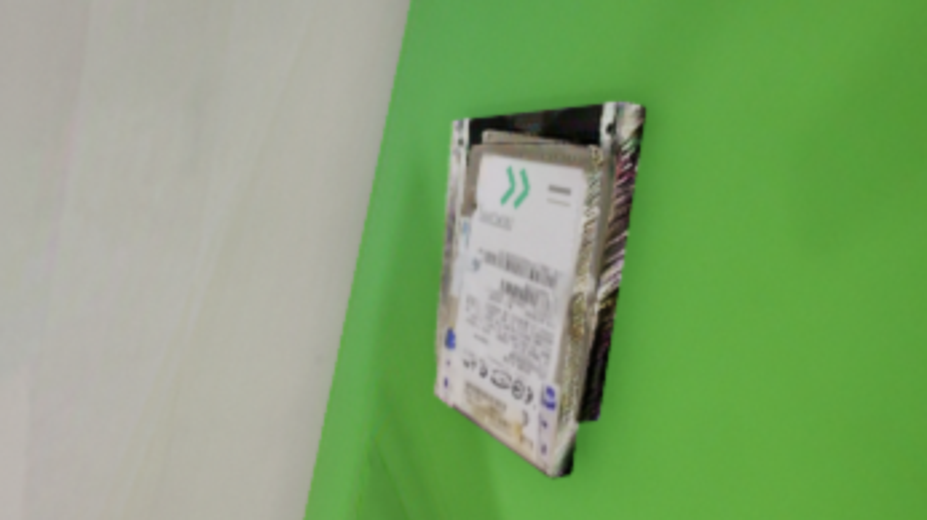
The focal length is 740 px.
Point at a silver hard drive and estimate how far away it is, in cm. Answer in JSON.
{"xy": [496, 373], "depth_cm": 24.3}
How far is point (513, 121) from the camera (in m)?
0.246
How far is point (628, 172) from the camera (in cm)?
21.1
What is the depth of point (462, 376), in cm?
25.9
